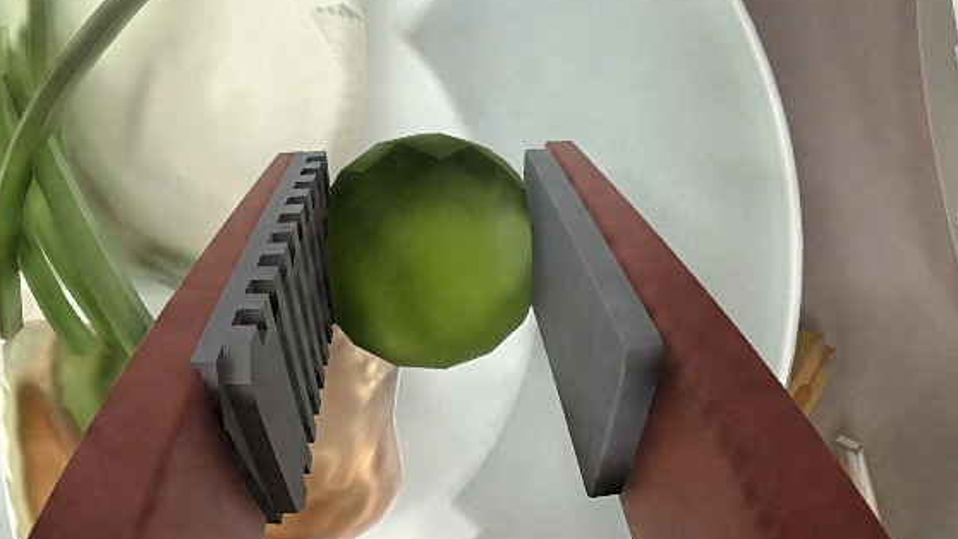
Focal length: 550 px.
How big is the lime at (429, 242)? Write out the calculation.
Real span ≈ 3.0 cm
Endpoints: (429, 134), (429, 368)
Apparent span = 368 − 134 = 234 px
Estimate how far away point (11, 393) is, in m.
0.076
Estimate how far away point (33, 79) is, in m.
0.076
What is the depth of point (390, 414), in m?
0.097
